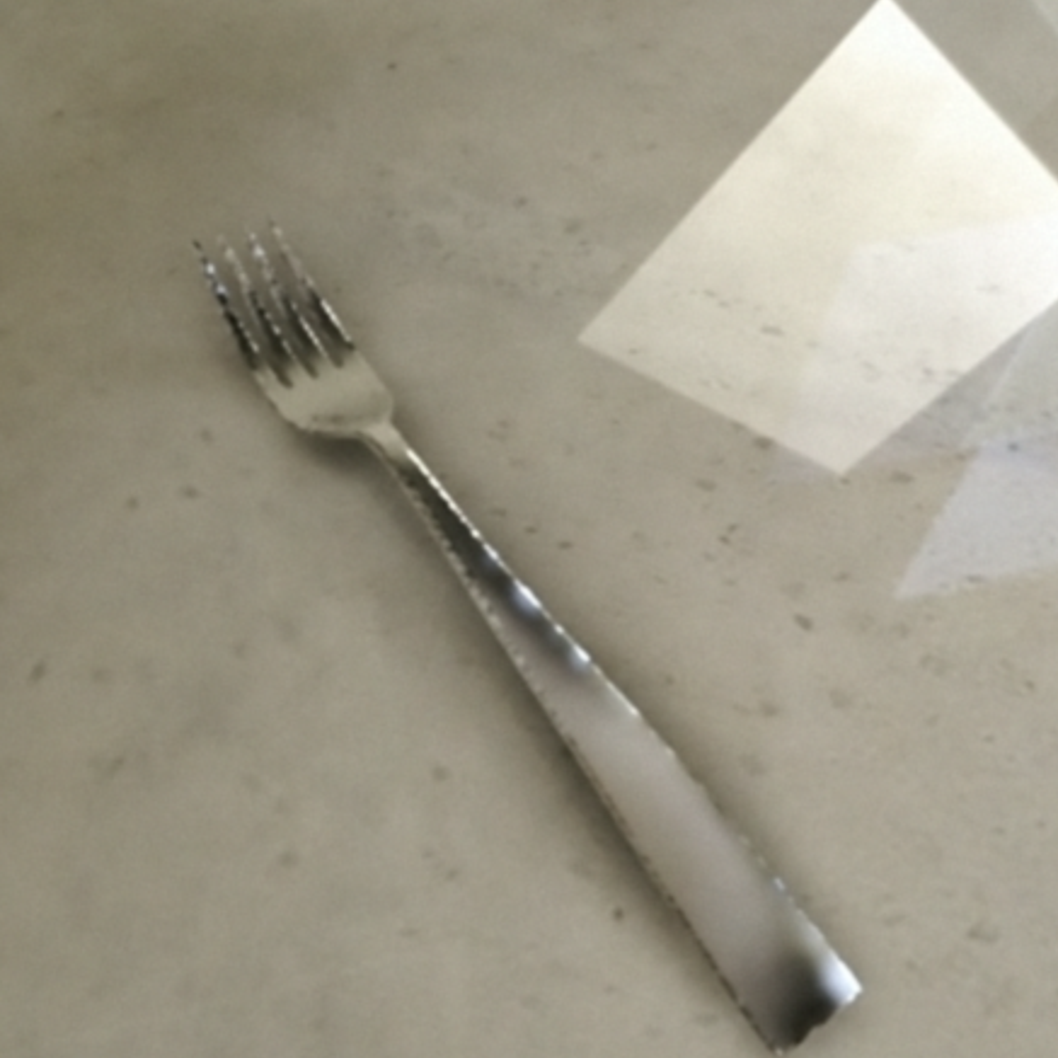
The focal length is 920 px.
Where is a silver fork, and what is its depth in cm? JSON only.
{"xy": [727, 887], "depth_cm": 13.2}
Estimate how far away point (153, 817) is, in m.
0.14
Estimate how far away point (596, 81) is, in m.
0.29
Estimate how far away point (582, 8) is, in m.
0.33
